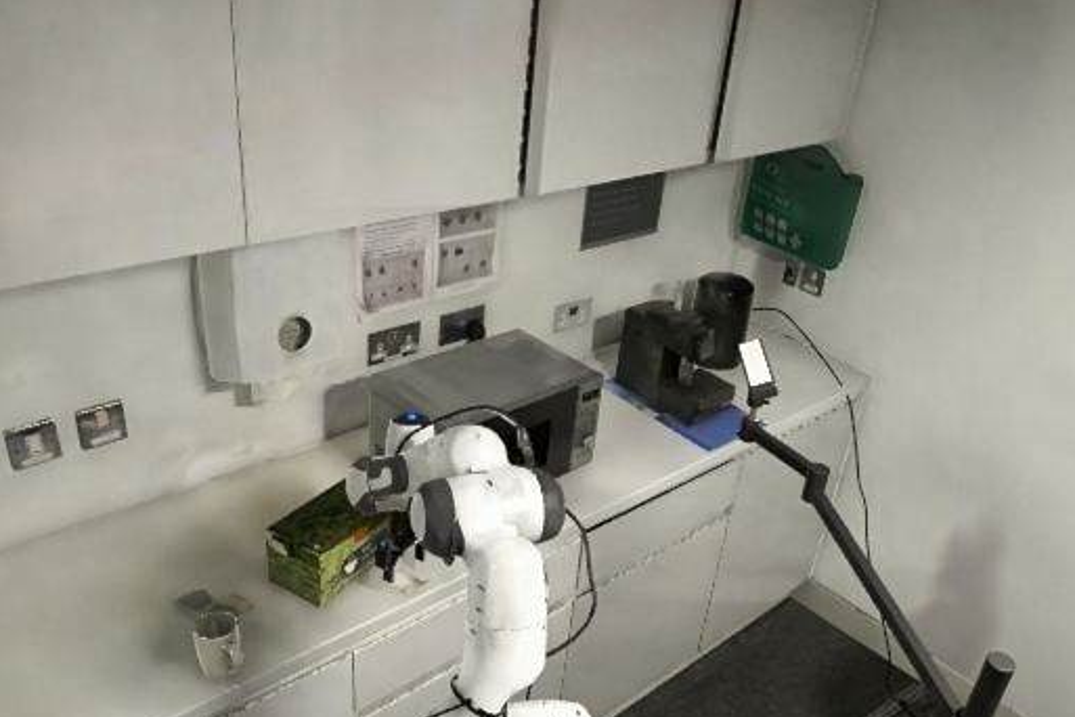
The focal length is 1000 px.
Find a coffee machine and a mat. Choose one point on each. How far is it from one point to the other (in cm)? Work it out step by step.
Coffee machine: at (665, 346), depth ≈ 262.5 cm
Mat: at (728, 424), depth ≈ 268.1 cm
Difference in the image plane ≈ 26.3 cm
Depth difference = 268.1 − 262.5 = 5.6 cm
Total distance = √(difference in the image plane² + depth difference²) = √(26.3² + 5.6²) = 26.9 cm
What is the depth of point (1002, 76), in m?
2.518
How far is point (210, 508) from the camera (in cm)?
208.6
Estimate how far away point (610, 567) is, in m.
2.433
